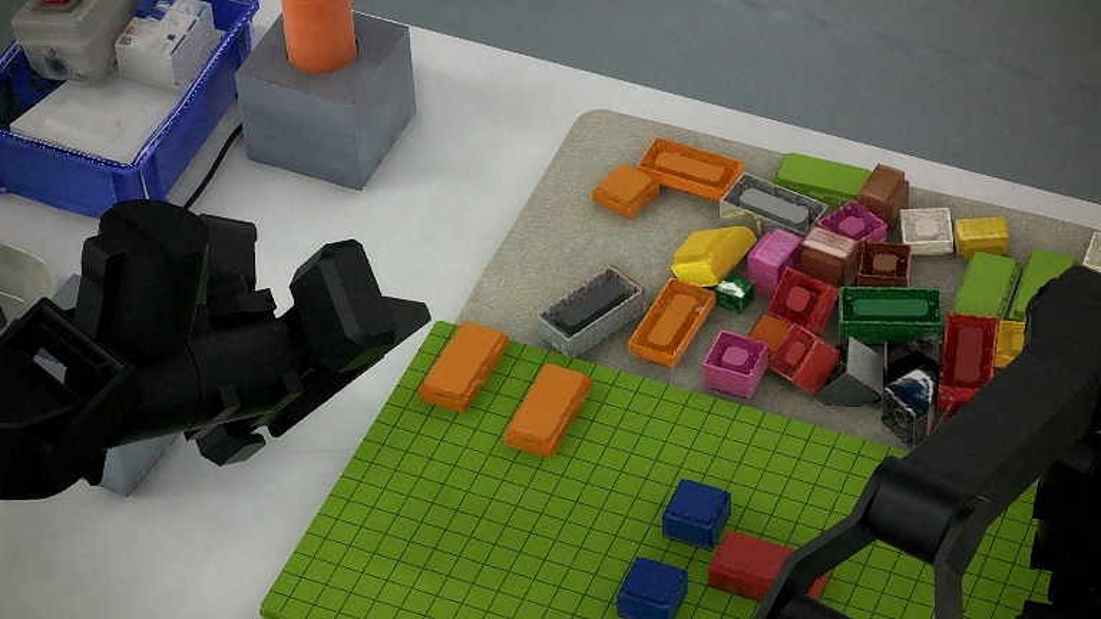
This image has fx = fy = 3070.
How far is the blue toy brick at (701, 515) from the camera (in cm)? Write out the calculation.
Physical span ~ 3.9 cm
Opposite edges: (666, 505), (726, 523)
Span in pixels = sqrt((726 - 666)**2 + (523 - 505)**2) = 63 px
Depth = focal length * physical span / span in pixels = 3070 * 3.9 / 63 = 190.0 cm
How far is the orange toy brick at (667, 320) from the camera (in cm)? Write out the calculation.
Physical span ~ 3.4 cm
Opposite edges: (649, 308), (693, 337)
Span in pixels = sqrt((693 - 649)**2 + (337 - 308)**2) = 53 px
Depth = focal length * physical span / span in pixels = 3070 * 3.4 / 53 = 196.9 cm
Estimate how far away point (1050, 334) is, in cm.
146.2
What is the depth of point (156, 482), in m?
1.944
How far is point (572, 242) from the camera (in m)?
2.010
